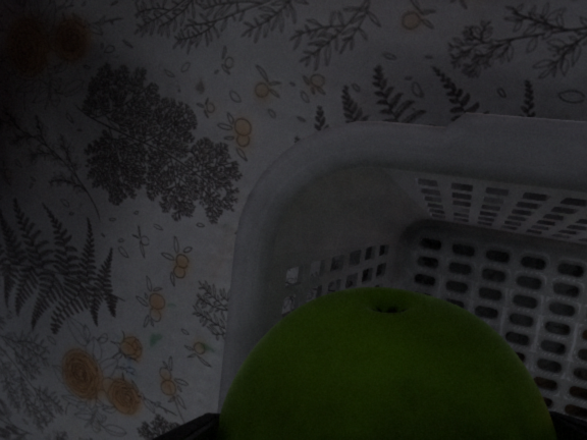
Tell me the distance from the camera to pixel (488, 36).
[a] 4 cm [b] 2 cm [c] 19 cm [d] 9 cm
Answer: c
What is the distance between pixel (488, 36) and the white plastic basket at (304, 195), measured point to point?
[a] 6 cm [b] 13 cm [c] 29 cm [d] 63 cm
Answer: b
ok so the white plastic basket at (304, 195) and pixel (294, 127), which one is further away from the camera in this shot
[a] pixel (294, 127) [b] the white plastic basket at (304, 195)
Answer: a
Could you estimate how far pixel (252, 244) is from the camera?
[a] 6 cm [b] 13 cm
Answer: b
depth check: pixel (392, 279) vs pixel (536, 232), which is farther
[a] pixel (392, 279) [b] pixel (536, 232)
Answer: a
what is distance of pixel (558, 422) to the camera
[a] 5 cm [b] 9 cm
Answer: b
camera to pixel (490, 203) distance pls
[a] 50 cm [b] 14 cm [c] 26 cm [d] 96 cm
Answer: b
Pixel (558, 422) from pixel (252, 244), distance?
[a] 15 cm [b] 23 cm [c] 9 cm
Answer: c
